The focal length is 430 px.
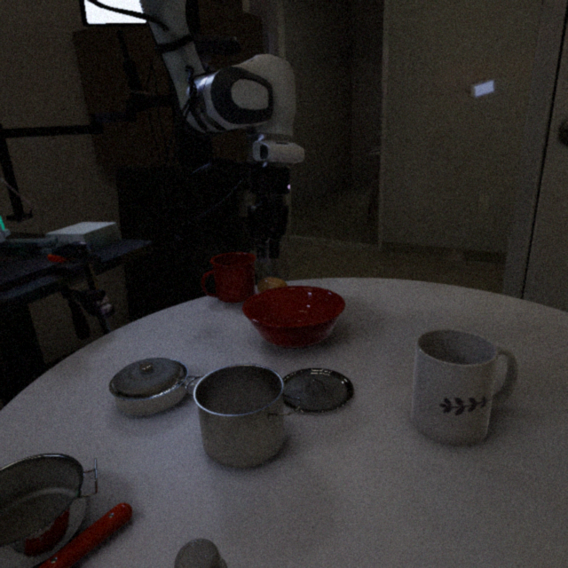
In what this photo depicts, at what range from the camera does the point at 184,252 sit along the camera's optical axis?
6.065 ft

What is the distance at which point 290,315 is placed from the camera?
746mm

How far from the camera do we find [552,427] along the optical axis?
1.541 feet

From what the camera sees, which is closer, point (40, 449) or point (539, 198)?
point (40, 449)

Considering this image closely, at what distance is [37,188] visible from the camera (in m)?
1.800

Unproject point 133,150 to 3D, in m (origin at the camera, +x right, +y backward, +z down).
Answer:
(-0.643, -1.832, -0.571)

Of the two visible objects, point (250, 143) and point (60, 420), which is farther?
point (250, 143)

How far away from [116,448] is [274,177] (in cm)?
49.6

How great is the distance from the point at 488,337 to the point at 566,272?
1.054 m

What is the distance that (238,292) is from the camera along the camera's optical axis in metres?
0.833

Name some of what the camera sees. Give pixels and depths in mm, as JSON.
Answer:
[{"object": "red bowl", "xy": [304, 311], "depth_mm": 747}, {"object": "fork", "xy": [125, 512], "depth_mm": 375}, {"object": "white mug", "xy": [459, 397], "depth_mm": 428}, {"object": "tall silver pot", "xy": [226, 426], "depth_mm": 414}, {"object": "red mug", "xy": [234, 272], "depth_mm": 817}]

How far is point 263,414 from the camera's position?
0.418 meters

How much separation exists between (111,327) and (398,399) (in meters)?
1.980

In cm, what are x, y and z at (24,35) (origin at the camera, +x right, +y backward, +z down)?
(-101.3, -167.4, -96.8)

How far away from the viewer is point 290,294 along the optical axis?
0.754 meters

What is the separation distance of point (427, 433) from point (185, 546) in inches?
11.19

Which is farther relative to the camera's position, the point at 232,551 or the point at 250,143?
the point at 250,143

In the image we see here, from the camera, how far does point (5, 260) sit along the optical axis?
754mm
